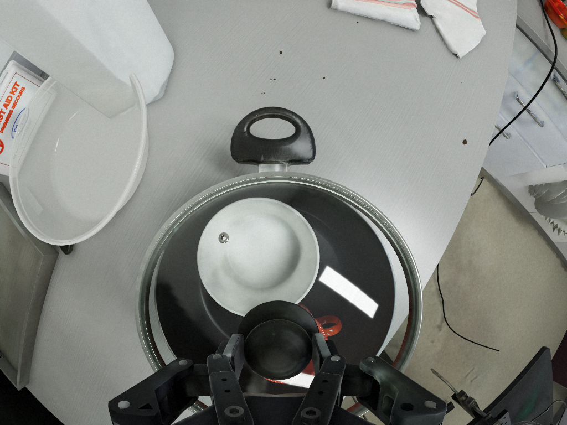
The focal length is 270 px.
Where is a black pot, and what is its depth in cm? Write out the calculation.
Position in the image: (294, 148)
Endpoints: (231, 140), (313, 137)
Apparent size = √((313 − 231)² + (140 − 137)²) = 82 px
Actual size ≈ 7.9 cm
Depth = focal length × actual size / apparent size = 270 × 7.9 / 82 = 26.0 cm
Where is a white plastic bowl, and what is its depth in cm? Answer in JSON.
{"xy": [57, 183], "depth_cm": 34.2}
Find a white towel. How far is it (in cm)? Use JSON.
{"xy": [462, 20], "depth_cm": 35.5}
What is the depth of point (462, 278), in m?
1.31
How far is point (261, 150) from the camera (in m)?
0.25
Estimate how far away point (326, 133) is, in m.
0.36
